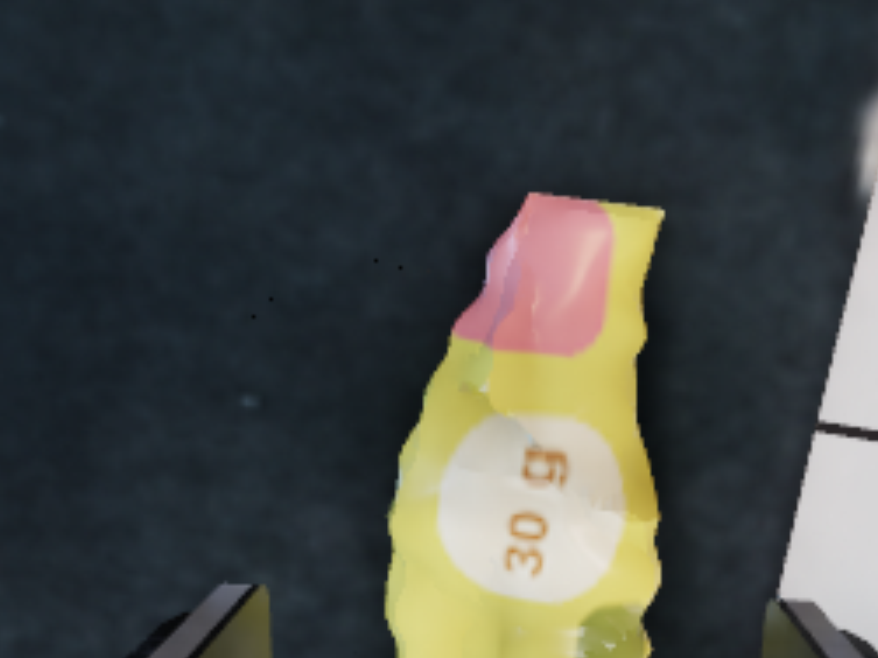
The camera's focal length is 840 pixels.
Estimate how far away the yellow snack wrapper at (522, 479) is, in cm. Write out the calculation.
Actual span ≈ 5.9 cm
Edges: (399, 475), (653, 485)
Apparent span = √((653 - 399)² + (485 - 475)²) = 254 px
Depth = focal length × actual span / apparent span = 840 × 5.9 / 254 = 19.5 cm
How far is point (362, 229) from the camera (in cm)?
19.4
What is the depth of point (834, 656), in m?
0.12
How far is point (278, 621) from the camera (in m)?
0.21
